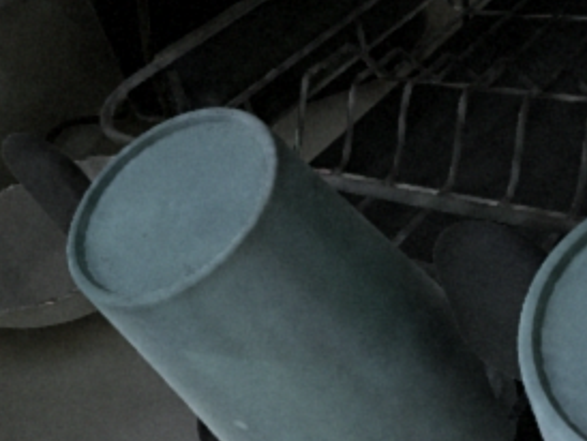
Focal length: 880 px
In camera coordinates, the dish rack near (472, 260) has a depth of 20.5 cm.
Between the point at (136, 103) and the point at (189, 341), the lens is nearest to the point at (189, 341).
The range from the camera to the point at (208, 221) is 19.8 cm.
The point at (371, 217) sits 42.5 cm from the camera.
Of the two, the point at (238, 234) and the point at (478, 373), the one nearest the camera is the point at (238, 234).
